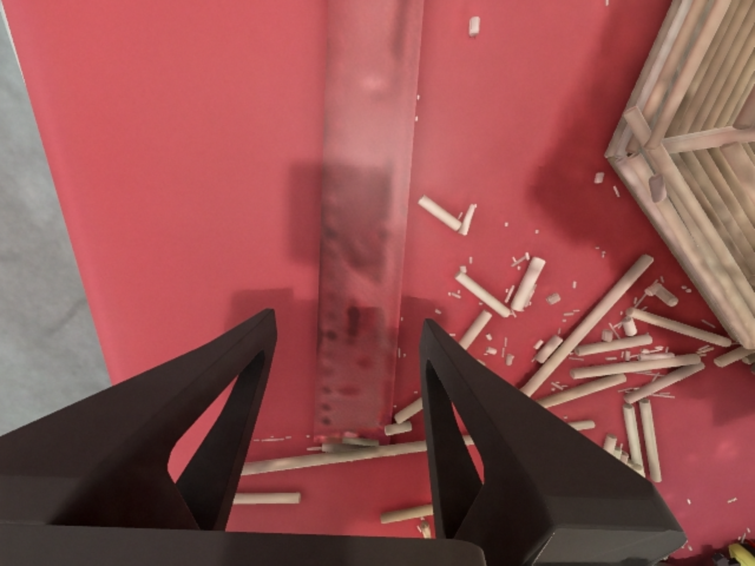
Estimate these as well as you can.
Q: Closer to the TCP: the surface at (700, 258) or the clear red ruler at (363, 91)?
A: the clear red ruler
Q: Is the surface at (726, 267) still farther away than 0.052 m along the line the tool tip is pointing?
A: nope
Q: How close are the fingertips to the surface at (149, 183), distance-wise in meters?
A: 0.109 m
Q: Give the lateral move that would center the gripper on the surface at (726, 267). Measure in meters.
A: 0.157 m to the right
